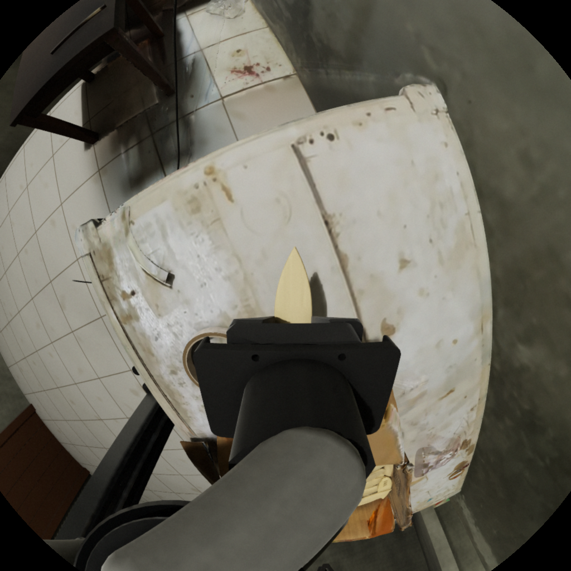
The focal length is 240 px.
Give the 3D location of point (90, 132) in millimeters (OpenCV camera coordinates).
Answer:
(-849, -664, 661)

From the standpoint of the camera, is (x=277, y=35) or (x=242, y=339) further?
(x=277, y=35)

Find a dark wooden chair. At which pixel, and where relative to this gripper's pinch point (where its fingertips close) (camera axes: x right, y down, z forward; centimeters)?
[136, 61], offset (-46.6, -72.8, 20.0)

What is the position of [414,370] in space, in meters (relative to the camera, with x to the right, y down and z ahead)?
(0.186, 0.122, 0.300)

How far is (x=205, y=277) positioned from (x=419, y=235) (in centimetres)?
25.4

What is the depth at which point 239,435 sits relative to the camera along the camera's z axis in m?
0.077

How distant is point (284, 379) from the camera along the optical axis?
0.094 m

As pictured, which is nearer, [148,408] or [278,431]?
[278,431]

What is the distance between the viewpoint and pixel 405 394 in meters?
0.312

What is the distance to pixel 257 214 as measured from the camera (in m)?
0.247

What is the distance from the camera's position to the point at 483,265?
261 millimetres

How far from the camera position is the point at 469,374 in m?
0.308

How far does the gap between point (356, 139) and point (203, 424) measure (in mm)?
444

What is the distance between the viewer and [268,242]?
0.836ft

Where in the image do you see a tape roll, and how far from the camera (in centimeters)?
(196, 337), 26.6 centimeters

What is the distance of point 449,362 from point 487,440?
327 mm

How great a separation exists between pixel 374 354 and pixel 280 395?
1.99 inches

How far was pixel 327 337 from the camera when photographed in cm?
11.9

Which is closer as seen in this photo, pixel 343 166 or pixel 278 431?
pixel 278 431
